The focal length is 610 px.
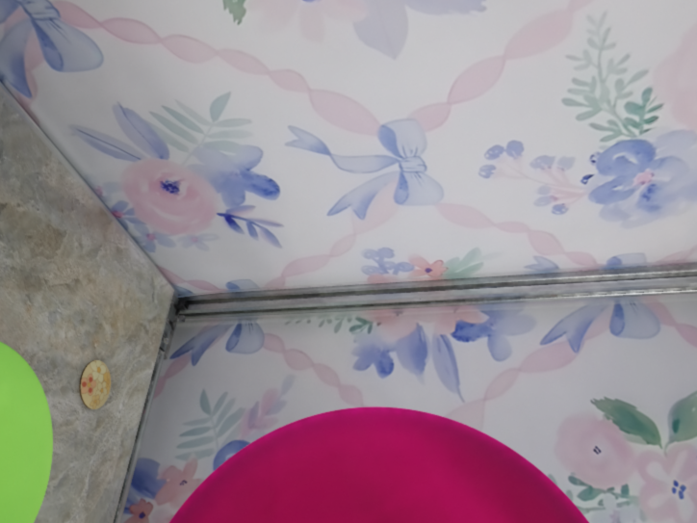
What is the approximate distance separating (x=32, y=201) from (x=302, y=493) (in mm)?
645

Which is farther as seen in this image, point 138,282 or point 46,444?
point 138,282

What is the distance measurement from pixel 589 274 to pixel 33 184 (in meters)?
0.700

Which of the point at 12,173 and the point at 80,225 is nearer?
the point at 12,173

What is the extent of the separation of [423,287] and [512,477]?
2.654 ft

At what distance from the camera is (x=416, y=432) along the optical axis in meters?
0.098

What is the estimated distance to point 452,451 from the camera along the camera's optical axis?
0.097 metres

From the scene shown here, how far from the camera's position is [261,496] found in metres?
0.095

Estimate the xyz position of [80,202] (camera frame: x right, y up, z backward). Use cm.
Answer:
(-31.6, 6.9, -72.0)

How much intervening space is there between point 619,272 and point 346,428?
2.708 feet

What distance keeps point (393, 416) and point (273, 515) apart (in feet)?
0.078

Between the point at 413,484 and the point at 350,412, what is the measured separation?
15mm

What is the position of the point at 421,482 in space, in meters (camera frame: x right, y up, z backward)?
(0.011, -0.034, -0.095)

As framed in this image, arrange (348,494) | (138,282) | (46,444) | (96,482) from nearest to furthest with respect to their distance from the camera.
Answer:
(348,494)
(46,444)
(96,482)
(138,282)

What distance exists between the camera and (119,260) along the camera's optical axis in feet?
2.592

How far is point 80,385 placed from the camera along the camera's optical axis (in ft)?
2.278

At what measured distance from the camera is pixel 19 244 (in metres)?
0.622

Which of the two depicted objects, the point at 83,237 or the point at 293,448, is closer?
the point at 293,448

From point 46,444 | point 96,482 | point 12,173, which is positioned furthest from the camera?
point 96,482

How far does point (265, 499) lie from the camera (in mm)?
95

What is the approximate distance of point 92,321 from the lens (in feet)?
2.386

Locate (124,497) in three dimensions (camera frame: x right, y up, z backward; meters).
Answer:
(-0.288, -0.303, -0.784)

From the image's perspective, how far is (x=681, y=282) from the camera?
0.809m
